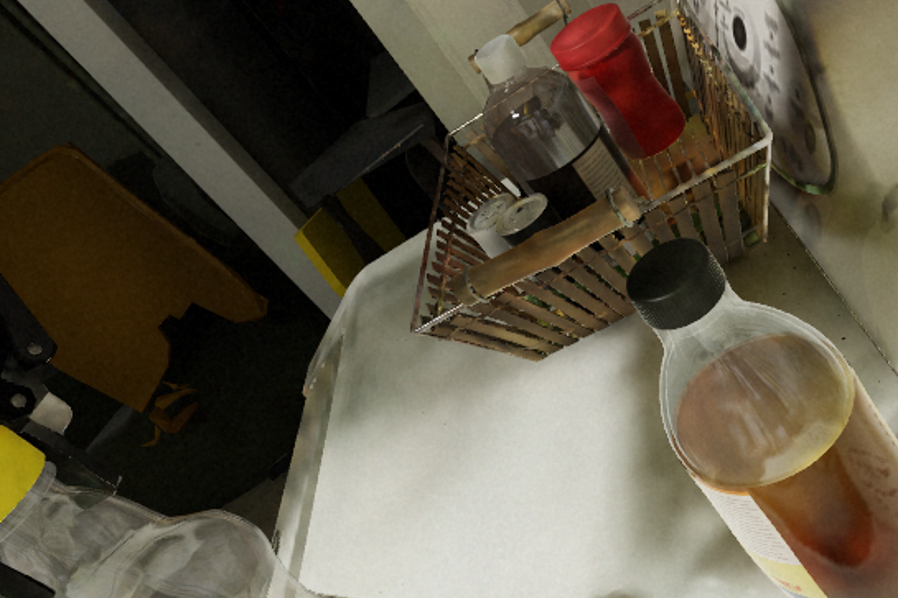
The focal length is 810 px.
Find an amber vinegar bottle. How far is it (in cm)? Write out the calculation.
Pixel: (829, 463)
Edge pixels: (725, 521), (884, 421)
Apparent size = √((884 − 725)² + (521 − 421)²) = 188 px
Real size ≈ 6.6 cm
Distance = focal length × real size ÷ apparent size = 810 × 6.6 ÷ 188 = 28.4 cm
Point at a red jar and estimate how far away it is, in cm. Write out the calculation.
Pixel: (636, 127)
Edge pixels: (603, 120), (658, 83)
Apparent size = √((658 − 603)² + (120 − 83)²) = 66 px
Real size ≈ 5.6 cm
Distance = focal length × real size ÷ apparent size = 810 × 5.6 ÷ 66 = 68.7 cm
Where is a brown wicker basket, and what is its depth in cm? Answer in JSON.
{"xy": [561, 239], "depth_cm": 41.6}
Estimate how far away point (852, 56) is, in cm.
44.3
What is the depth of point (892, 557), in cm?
28.7
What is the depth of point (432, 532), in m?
0.531
